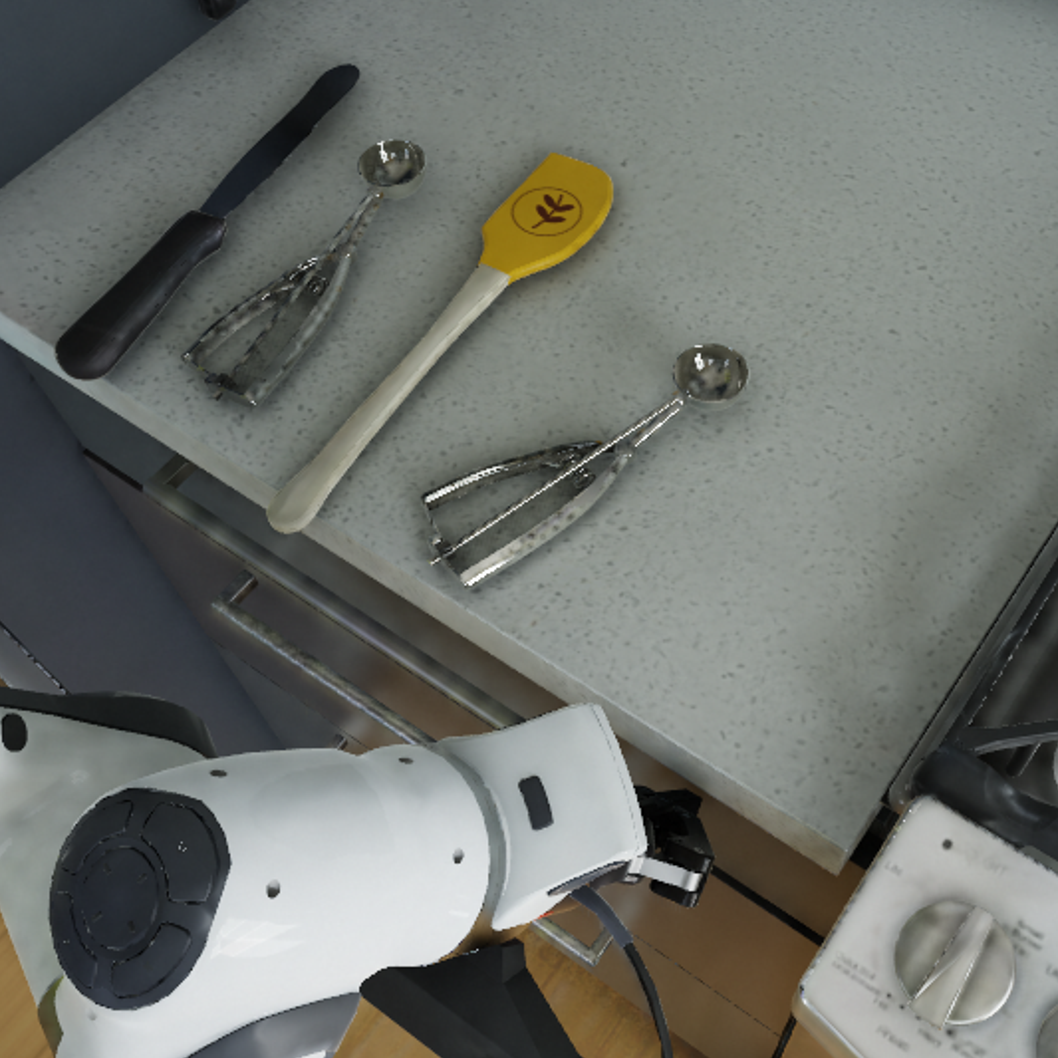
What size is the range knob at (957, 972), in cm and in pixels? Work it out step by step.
True size ≈ 5.2 cm
Endpoints: (935, 903), (975, 1024)
Apparent size = √((975 − 935)² + (1024 − 903)²) = 127 px
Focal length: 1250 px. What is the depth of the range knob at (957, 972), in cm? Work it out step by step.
Distance from the camera = focal length × true size ÷ apparent size = 1250 × 5.2 ÷ 127 = 51.2 cm
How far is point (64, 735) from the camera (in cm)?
46.5
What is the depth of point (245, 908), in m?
0.388
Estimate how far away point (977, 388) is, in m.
0.718
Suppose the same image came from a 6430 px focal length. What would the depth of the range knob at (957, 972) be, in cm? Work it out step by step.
Distance from the camera = focal length × true size ÷ apparent size = 6430 × 5.2 ÷ 127 = 263.3 cm
